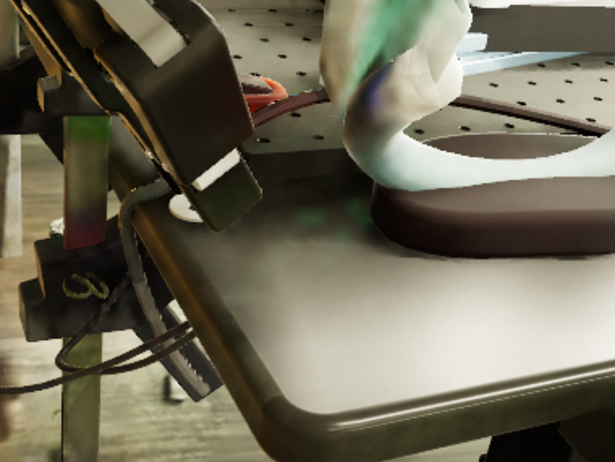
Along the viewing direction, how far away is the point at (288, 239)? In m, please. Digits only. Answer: 0.36
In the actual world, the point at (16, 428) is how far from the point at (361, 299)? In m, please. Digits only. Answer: 1.16
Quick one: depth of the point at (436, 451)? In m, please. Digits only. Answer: 1.45
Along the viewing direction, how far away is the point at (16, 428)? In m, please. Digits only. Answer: 1.38
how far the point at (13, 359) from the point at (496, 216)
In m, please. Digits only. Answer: 1.29
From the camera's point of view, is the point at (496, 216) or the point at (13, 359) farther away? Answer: point at (13, 359)
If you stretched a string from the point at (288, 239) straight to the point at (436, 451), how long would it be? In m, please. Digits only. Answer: 1.16
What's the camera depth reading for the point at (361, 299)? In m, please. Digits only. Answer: 0.33
